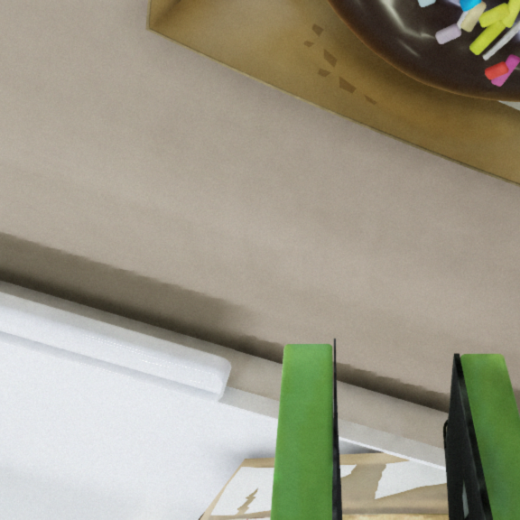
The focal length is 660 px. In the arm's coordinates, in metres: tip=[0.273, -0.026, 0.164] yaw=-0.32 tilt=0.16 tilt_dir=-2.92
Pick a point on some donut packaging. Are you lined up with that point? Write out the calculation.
Donut packaging: pixel (234, 501)
Where the gripper would land: (422, 105)
Offset right in the picture: about -0.063 m
Offset up in the picture: about -0.172 m
Picture right, in the arm's axes = (cos(yaw), sin(yaw)) = (cos(-0.32), sin(-0.32)) = (0.949, -0.315)
Picture up, in the arm's axes = (-sin(yaw), cos(yaw)) = (0.315, 0.949)
Move = offset right * picture right + offset up * picture up = -0.063 * (0.949, -0.315) + (-0.172) * (0.315, 0.949) = (-0.114, -0.143) m
Goal = tip + move = (0.273, -0.026) + (-0.114, -0.143) = (0.159, -0.169) m
Length of the move = sqrt((-0.114)^2 + (-0.143)^2) = 0.183 m
Lined up (within 0.02 m)? 0.183 >= 0.02, so no
